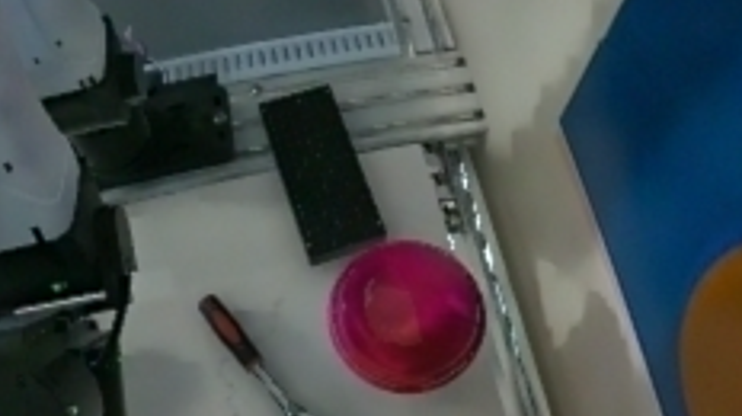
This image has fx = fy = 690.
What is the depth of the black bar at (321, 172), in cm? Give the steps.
Real span ≈ 6.3 cm
Edges: (282, 186), (357, 161)
Span in pixels = √((357 − 282)² + (186 − 161)²) = 79 px
Depth = focal length × real span / span in pixels = 690 × 6.3 / 79 = 55.0 cm
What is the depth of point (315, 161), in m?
0.529
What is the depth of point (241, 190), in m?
0.531
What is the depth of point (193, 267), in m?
0.504
